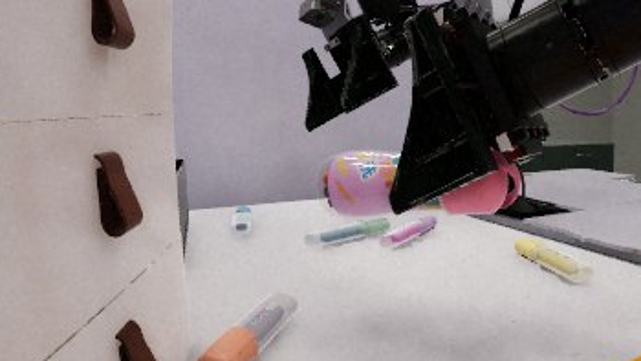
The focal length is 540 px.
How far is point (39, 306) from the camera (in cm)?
15.3
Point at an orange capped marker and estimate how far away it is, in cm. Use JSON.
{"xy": [277, 305], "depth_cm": 37.9}
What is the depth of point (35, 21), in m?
0.150
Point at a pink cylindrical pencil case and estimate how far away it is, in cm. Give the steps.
Pixel: (341, 182)
Edges: (358, 150), (358, 219)
Apparent size = 219 − 150 = 69 px
Actual size ≈ 4.7 cm
Depth = focal length × actual size ÷ apparent size = 540 × 4.7 ÷ 69 = 36.8 cm
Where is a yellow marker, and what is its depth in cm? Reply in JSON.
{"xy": [577, 266], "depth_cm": 43.9}
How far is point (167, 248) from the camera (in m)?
0.300
